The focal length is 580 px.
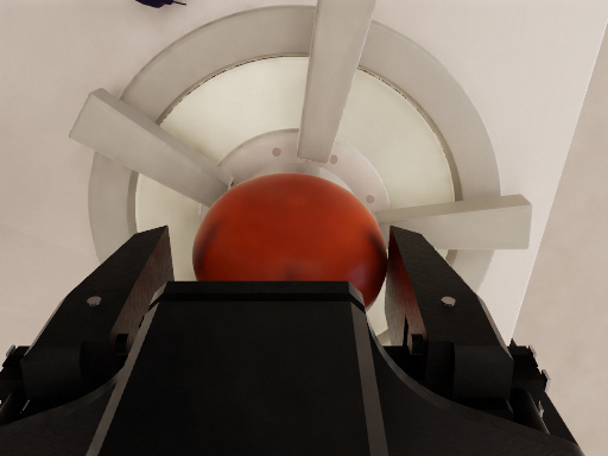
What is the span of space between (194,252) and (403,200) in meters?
0.071

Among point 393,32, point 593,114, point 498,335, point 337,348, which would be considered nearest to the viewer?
point 337,348

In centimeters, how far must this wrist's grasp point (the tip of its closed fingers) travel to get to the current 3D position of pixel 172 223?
5.1

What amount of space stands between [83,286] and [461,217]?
10.6 cm

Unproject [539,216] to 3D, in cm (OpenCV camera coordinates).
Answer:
(7.7, -0.4, 19.0)

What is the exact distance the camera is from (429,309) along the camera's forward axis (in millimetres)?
110

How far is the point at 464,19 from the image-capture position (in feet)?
0.548

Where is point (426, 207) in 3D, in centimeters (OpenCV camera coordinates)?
(3.7, -0.6, 17.7)

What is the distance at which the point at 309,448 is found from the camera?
0.175 ft

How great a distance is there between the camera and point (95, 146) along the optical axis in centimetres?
16.2

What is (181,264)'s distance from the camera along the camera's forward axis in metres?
0.193

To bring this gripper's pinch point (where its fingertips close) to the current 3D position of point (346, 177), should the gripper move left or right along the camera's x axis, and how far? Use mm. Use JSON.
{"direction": "right", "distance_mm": 19}

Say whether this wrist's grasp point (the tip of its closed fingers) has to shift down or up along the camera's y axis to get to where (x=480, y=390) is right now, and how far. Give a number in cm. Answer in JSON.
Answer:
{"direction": "down", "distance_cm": 1.8}

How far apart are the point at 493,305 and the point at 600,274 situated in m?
0.765

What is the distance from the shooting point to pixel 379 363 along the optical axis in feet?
0.268

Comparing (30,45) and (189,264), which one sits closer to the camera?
(30,45)

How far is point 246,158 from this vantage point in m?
0.174

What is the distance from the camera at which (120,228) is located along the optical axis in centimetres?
18.3

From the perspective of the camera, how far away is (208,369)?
6.3cm

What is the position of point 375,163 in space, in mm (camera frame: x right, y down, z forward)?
(22, -20, 179)

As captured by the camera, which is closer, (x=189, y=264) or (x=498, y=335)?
(x=498, y=335)

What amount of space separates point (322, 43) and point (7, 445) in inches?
4.50

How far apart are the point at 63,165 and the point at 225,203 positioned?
0.067 meters

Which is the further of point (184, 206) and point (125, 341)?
point (184, 206)

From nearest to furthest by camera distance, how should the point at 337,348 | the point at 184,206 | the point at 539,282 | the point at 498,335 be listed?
the point at 337,348, the point at 498,335, the point at 184,206, the point at 539,282

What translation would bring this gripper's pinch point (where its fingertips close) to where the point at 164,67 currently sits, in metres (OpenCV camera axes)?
(-0.033, -0.056, 0.013)

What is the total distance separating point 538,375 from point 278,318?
0.199ft
